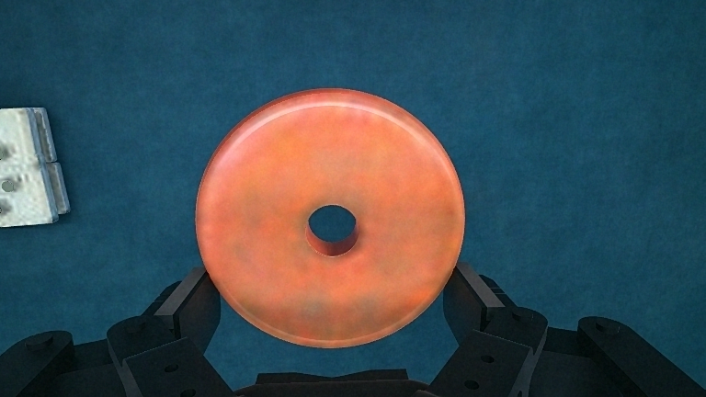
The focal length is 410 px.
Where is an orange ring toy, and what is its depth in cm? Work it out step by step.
Pixel: (285, 155)
Endpoints: (196, 218), (464, 218)
Size in the image = 464 - 196 = 268 px
Real size: about 8.5 cm
Depth = focal length * real size / size in the image = 410 * 8.5 / 268 = 13.0 cm
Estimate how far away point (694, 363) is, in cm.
30.6
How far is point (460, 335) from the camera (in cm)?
13.0
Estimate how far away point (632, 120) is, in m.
0.255
